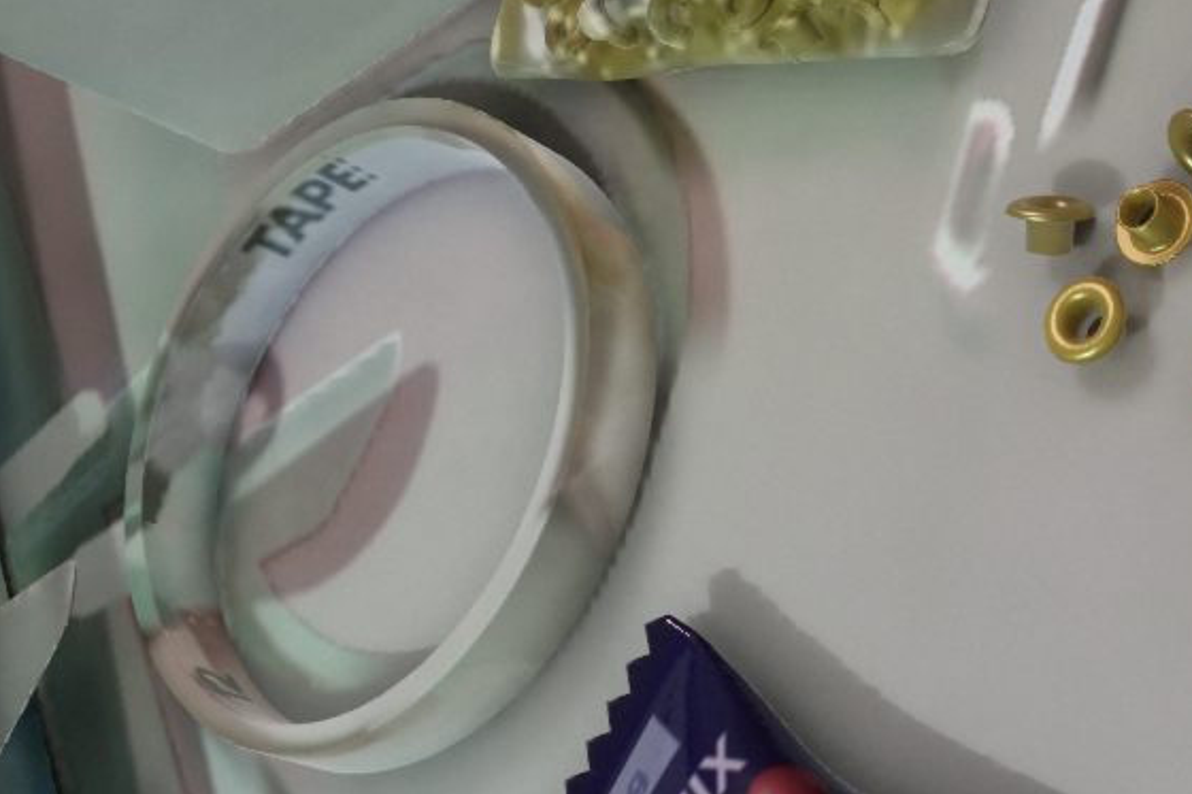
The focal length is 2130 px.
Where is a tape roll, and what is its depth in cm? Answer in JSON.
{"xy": [271, 230], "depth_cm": 28.0}
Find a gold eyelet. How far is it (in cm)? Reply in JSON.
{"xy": [1190, 133], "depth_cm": 20.0}
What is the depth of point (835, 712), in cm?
21.4
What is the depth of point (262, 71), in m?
0.287
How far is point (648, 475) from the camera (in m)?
0.239
